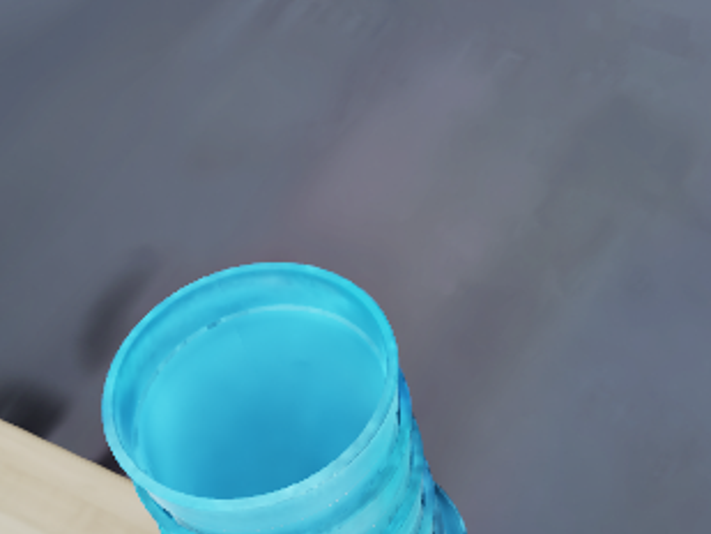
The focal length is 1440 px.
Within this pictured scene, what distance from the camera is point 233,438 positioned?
428 millimetres

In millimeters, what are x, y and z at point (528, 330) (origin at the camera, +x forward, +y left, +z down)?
(1984, -238, 88)

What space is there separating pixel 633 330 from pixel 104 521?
50.87 inches

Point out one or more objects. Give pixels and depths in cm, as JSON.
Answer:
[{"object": "blue cup", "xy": [263, 452], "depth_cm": 44.0}]

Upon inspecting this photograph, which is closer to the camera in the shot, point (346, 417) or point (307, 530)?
point (307, 530)

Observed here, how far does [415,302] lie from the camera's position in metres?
2.050

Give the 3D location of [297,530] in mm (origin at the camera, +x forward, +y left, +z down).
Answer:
(361, 14, 65)

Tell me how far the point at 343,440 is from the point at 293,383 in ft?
0.096

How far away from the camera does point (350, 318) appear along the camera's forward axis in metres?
0.389

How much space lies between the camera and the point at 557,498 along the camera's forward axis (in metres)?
1.810

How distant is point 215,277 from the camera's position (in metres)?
0.389

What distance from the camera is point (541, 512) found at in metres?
1.802

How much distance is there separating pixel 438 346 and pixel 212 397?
1.590 meters

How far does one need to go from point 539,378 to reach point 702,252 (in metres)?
0.311

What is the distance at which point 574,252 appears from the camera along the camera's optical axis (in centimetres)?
205.8

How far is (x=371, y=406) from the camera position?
41.3 cm
